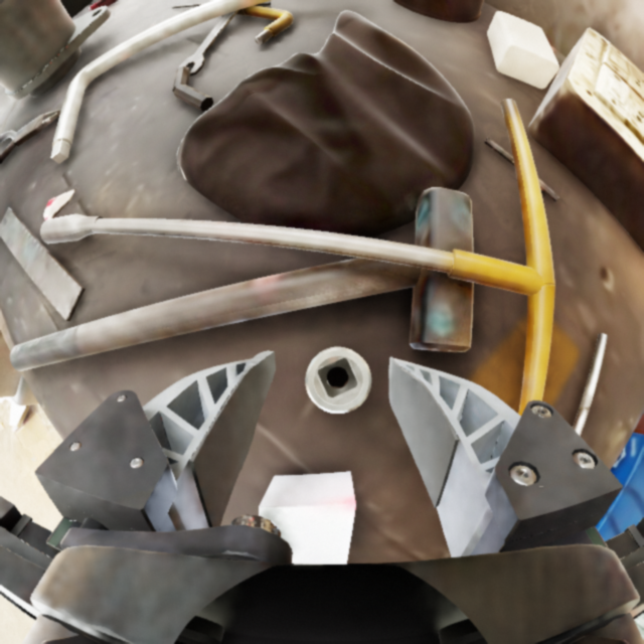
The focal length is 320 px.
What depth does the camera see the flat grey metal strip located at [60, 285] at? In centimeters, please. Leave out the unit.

15.6

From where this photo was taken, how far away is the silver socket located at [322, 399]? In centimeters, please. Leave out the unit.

11.1

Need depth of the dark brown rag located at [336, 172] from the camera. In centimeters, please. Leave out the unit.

13.4

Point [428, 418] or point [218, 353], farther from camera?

point [218, 353]

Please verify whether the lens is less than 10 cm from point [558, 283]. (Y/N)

N

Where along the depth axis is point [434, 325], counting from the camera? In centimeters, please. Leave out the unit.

12.6

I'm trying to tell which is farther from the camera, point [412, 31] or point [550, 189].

point [412, 31]

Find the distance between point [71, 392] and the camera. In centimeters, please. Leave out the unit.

15.4

